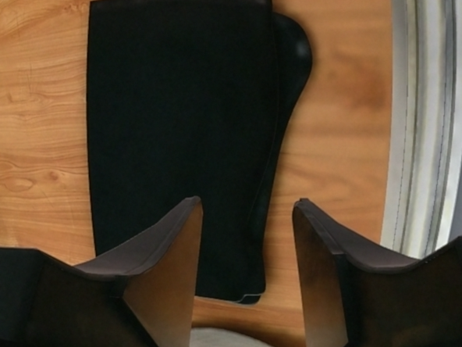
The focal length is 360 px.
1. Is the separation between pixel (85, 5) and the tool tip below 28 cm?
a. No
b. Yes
b
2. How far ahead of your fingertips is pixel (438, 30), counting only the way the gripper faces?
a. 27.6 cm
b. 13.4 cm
b
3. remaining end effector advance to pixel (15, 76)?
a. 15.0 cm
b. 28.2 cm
a
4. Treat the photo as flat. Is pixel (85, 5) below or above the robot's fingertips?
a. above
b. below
a
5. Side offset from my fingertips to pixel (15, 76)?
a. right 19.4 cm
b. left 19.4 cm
b
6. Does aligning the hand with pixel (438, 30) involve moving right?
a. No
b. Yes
b
